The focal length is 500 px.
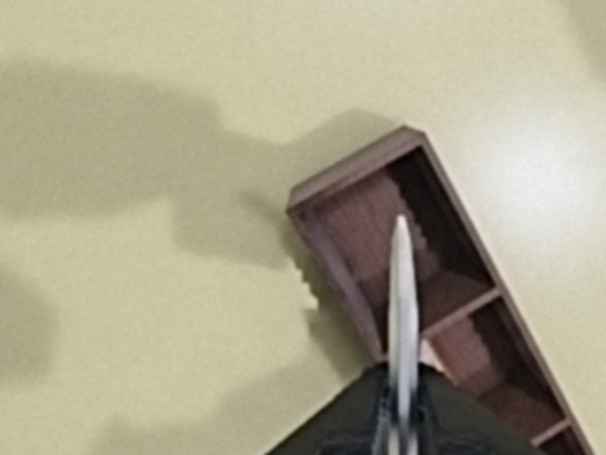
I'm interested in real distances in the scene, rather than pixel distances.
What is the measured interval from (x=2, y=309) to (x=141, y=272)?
67mm

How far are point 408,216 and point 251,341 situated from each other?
0.107 meters

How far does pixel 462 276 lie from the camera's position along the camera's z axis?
24.7 centimetres

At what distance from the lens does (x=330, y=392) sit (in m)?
0.294

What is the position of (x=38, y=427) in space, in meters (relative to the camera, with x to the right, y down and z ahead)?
(-0.128, 0.097, 0.302)

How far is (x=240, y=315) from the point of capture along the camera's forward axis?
28.3 centimetres

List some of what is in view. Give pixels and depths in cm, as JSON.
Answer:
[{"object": "white sachet", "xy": [401, 274], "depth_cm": 11.7}]

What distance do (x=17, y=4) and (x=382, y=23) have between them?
0.169 m

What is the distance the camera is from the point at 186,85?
0.252 m

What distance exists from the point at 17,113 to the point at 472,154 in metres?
0.224

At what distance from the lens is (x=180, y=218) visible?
0.887 feet

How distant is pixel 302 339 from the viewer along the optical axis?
0.286m

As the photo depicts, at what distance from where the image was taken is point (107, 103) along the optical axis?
25.7 cm

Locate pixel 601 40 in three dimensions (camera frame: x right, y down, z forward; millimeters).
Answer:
(163, -102, 235)

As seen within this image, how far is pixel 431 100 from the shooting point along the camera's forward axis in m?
0.248
